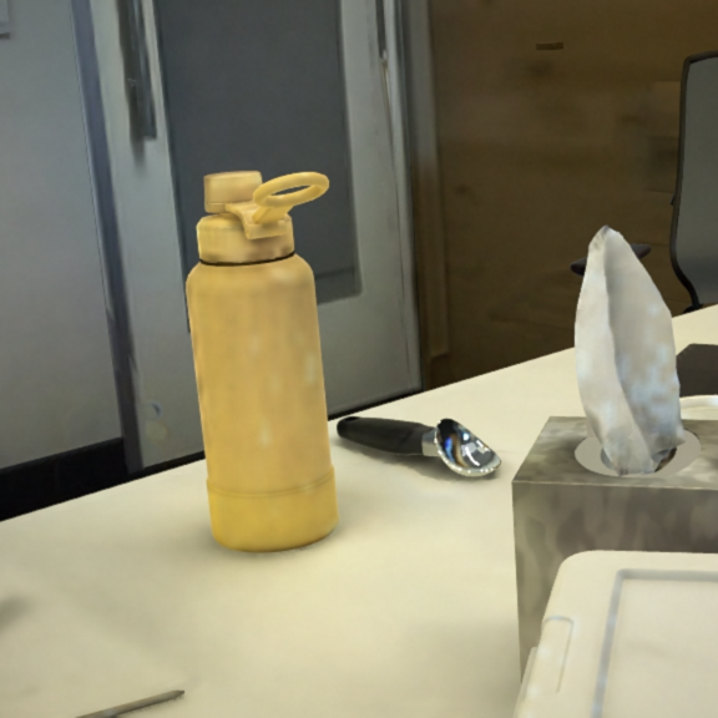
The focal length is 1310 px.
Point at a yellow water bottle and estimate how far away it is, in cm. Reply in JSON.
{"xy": [246, 446], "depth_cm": 90.2}
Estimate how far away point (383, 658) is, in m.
0.761
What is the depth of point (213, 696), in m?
0.730
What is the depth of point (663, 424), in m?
0.695
